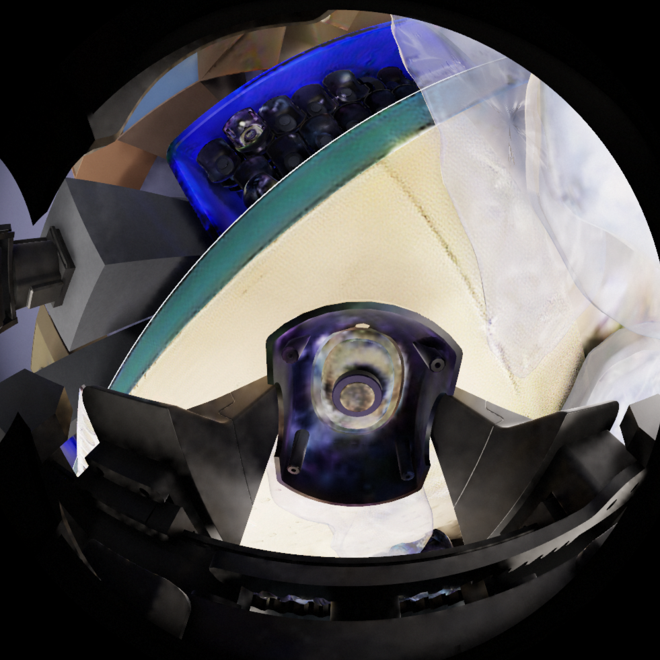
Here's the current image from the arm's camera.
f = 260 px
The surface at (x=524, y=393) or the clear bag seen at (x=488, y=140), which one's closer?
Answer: The clear bag seen at (x=488, y=140)
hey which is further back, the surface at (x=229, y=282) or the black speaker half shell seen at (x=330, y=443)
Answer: The surface at (x=229, y=282)
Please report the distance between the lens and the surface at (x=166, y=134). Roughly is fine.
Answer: 47 cm
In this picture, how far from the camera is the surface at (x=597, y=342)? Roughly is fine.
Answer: 15 cm
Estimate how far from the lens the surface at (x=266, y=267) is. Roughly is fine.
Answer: 15 cm
